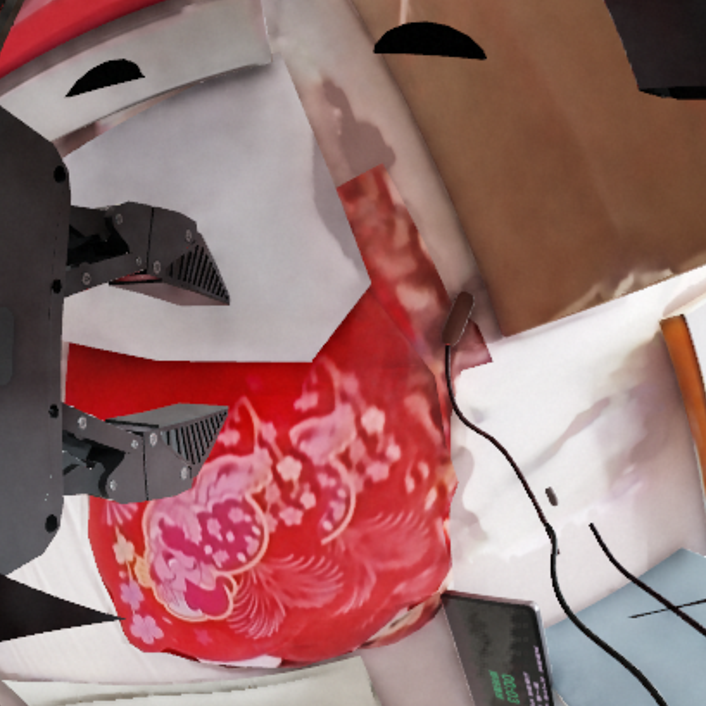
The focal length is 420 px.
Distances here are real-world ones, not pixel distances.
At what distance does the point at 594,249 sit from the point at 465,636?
0.774ft

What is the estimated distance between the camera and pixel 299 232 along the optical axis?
0.244m

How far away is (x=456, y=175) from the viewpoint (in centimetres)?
23.8

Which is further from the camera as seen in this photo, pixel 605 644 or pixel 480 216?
pixel 480 216

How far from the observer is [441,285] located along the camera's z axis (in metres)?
0.255

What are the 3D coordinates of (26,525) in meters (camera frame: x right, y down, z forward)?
(-0.059, 0.032, 0.056)

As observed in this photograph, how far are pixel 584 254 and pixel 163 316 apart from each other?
0.736 ft

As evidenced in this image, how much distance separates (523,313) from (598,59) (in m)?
0.141

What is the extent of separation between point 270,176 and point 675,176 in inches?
8.91

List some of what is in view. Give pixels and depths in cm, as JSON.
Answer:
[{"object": "black cables", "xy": [453, 327], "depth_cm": 24.3}, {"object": "black smartphone", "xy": [497, 639], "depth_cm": 20.2}]

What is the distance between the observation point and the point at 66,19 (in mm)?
164

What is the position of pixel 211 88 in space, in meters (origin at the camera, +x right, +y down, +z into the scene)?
(-0.107, -0.199, 0.263)

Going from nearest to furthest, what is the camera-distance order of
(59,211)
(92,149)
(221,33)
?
(59,211) → (221,33) → (92,149)

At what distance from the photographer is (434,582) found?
0.774ft

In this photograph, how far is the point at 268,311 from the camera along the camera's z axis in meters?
0.236

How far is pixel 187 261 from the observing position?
0.510ft

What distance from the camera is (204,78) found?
25.4 centimetres

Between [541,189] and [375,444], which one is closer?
[541,189]
